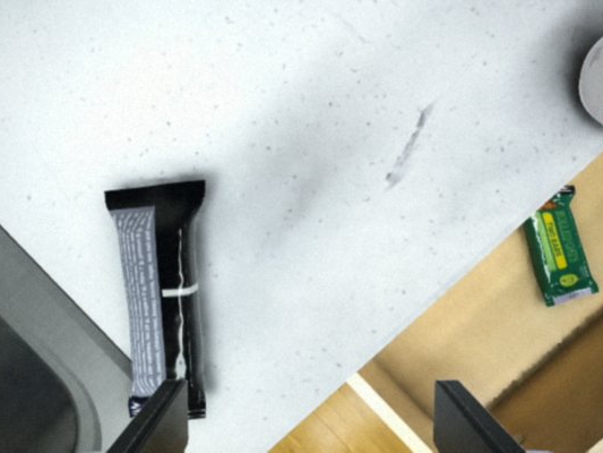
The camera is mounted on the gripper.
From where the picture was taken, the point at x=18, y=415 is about 33 cm away.
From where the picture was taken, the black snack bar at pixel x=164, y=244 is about 17 cm away.
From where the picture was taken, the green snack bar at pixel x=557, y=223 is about 31 cm away.
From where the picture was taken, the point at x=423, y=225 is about 19 cm away.
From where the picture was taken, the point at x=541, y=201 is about 18 cm away.
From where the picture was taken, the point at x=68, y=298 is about 20 cm away.
